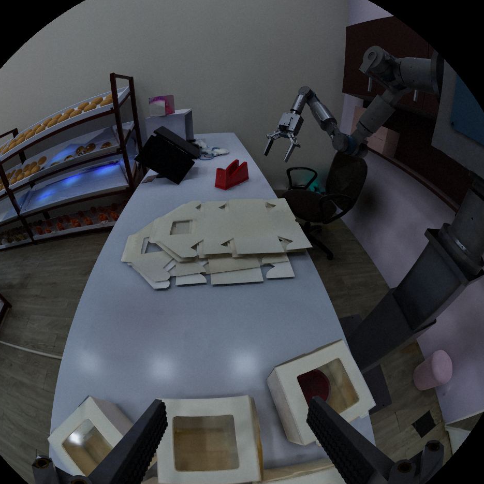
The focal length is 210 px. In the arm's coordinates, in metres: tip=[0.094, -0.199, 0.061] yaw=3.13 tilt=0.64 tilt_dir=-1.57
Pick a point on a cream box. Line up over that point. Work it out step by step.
Cream box: pixel (209, 452)
Going straight down, the gripper lands at: (233, 413)
Offset right in the picture ≈ -0.029 m
Offset up in the picture ≈ -0.056 m
Picture right, in the arm's axes = (cos(yaw), sin(yaw)) = (cos(3.13), sin(3.13)) = (-1.000, 0.012)
Picture up, in the arm's axes = (-sin(yaw), cos(yaw)) = (-0.012, -1.000)
Move = offset right * picture right + offset up * picture up = -0.029 * (-1.000, 0.012) + (-0.056) * (-0.012, -1.000) = (0.030, 0.056) m
New position = tip + move = (0.094, -0.199) + (0.030, 0.056) = (0.124, -0.143) m
Length of the move = sqrt(0.030^2 + 0.056^2) = 0.064 m
Lined up to begin with (within 0.02 m)? 0.064 >= 0.02, so no
